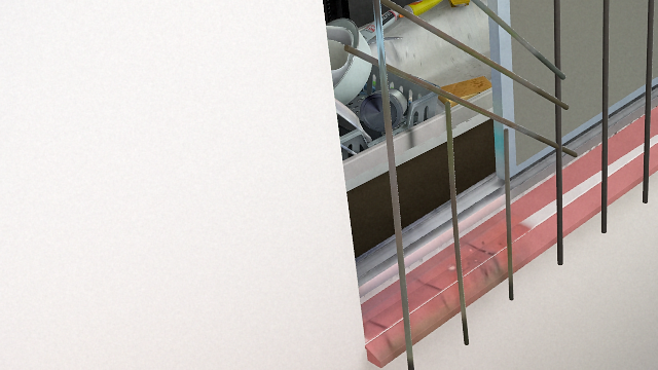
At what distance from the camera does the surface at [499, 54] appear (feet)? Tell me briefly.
In camera coordinates, the surface at [499, 54] has a depth of 6.9 ft.
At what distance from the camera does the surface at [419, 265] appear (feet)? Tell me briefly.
In camera coordinates, the surface at [419, 265] has a depth of 6.8 ft.
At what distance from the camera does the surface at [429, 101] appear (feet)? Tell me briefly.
In camera coordinates, the surface at [429, 101] has a depth of 8.2 ft.
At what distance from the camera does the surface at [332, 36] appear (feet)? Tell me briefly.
In camera coordinates, the surface at [332, 36] has a depth of 8.6 ft.
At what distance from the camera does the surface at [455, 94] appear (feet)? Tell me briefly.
In camera coordinates, the surface at [455, 94] has a depth of 8.6 ft.
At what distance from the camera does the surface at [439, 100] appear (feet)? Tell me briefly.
In camera coordinates, the surface at [439, 100] has a depth of 8.7 ft.
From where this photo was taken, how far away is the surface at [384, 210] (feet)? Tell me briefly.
The z-distance from the camera to the surface at [384, 210] is 8.2 ft.
